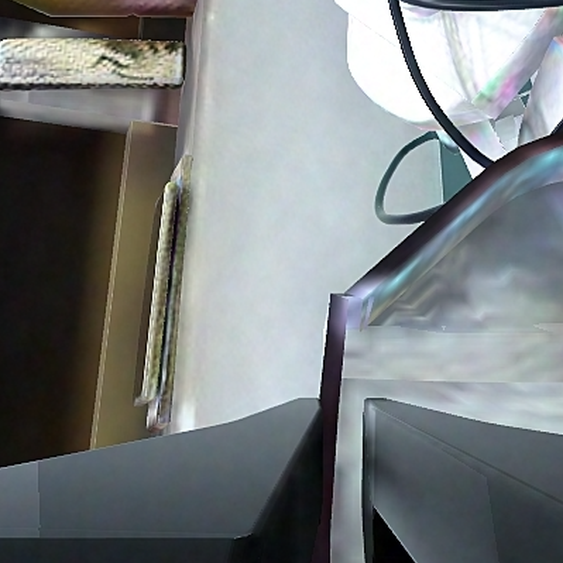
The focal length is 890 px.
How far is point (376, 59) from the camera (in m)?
0.411
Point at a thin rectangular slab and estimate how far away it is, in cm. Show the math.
Position in the image: (153, 337)
Opposite edges: (143, 404), (166, 186)
Size in pixels = sqrt((166 - 143)**2 + (404 - 186)**2) = 219 px
Physical size ~ 14.3 cm
Distance from the camera = focal length * physical size / size in pixels = 890 * 14.3 / 219 = 58.1 cm
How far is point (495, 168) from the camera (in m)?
0.111
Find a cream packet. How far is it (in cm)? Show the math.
Position in the image: (48, 72)
Opposite edges: (90, 39), (90, 89)
Size in pixels = 89 - 39 = 50 px
Physical size ~ 3.8 cm
Distance from the camera = focal length * physical size / size in pixels = 890 * 3.8 / 50 = 67.6 cm
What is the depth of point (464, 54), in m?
0.362
